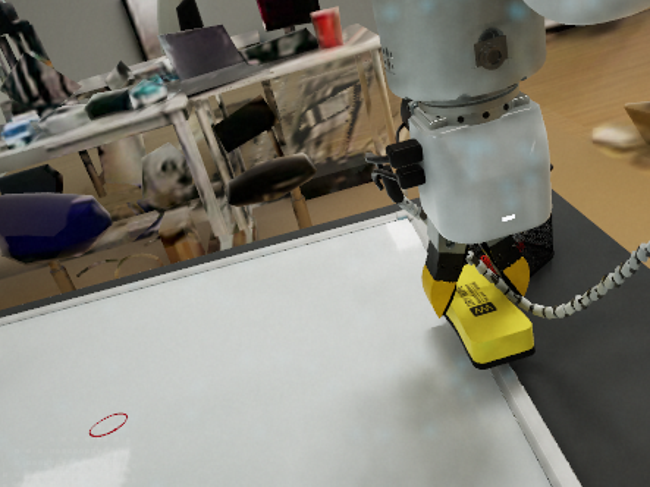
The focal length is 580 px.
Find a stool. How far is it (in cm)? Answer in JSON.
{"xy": [34, 213], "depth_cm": 199.4}
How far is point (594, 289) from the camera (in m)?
0.421
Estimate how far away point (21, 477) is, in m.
0.520
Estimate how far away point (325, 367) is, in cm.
54.6
